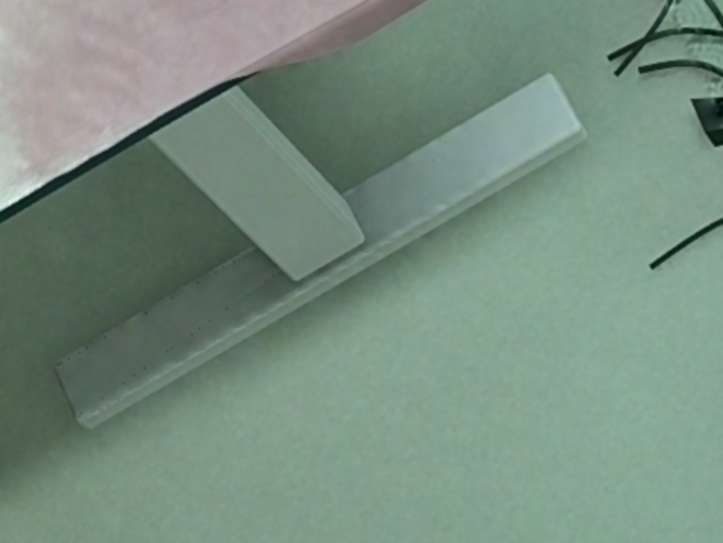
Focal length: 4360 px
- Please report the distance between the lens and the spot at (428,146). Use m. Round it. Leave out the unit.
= 4.1
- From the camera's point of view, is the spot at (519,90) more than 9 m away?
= no
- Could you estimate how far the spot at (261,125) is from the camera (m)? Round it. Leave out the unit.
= 3.9
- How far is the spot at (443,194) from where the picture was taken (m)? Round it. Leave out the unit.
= 4.1
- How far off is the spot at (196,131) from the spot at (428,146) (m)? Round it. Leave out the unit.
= 0.4
